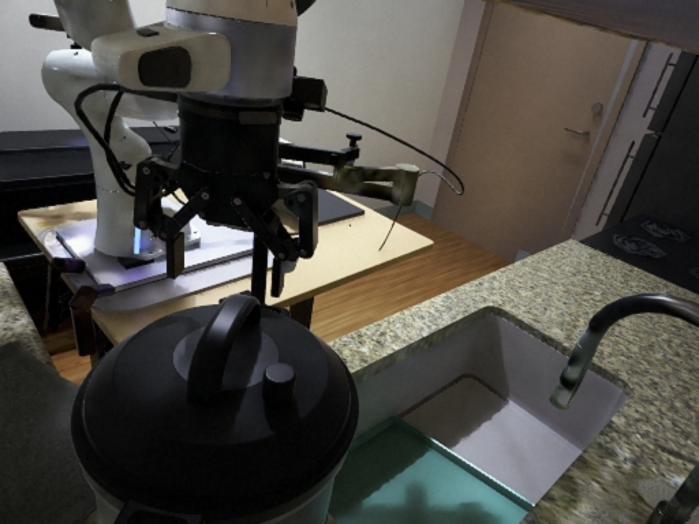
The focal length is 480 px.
(1) I want to know how far the cooker lid at x=284, y=405 is from pixel x=178, y=478.
Solution: 0.101 m
(2) Quick one: depth of the cooker lid at x=284, y=405?
Solution: 0.427 m
(3) Can you tell how far pixel x=206, y=474 is from the camera?
Solution: 0.378 m
(4) Any idea how far pixel x=351, y=247 is from pixel x=41, y=160?
Solution: 1.249 m
(5) How far is pixel x=351, y=247 from me, looking through this camera?
Solution: 1.294 m
(6) How far into the scene is pixel x=41, y=160, counting from the camera?
Solution: 1.733 m
(7) I need the actual distance from pixel x=206, y=474 to pixel x=240, y=122, not the on-screen one.
Solution: 0.271 m
